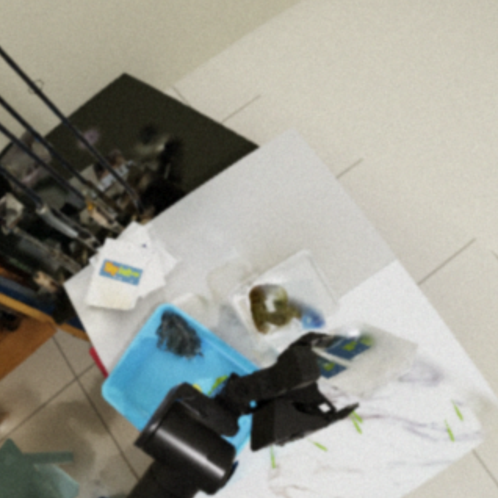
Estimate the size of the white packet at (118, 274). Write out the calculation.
True size ≈ 14.0 cm
Endpoints: (107, 306), (129, 244)
Apparent size = sqrt((129 - 107)^2 + (306 - 244)^2) = 66 px
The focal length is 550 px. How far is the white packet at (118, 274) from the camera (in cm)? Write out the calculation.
Distance from the camera = focal length * true size / apparent size = 550 * 14.0 / 66 = 116.7 cm
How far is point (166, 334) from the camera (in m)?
1.086
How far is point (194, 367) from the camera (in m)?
1.082
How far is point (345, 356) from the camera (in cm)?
101.3
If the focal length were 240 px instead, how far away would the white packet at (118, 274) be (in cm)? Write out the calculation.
Distance from the camera = focal length * true size / apparent size = 240 * 14.0 / 66 = 50.9 cm
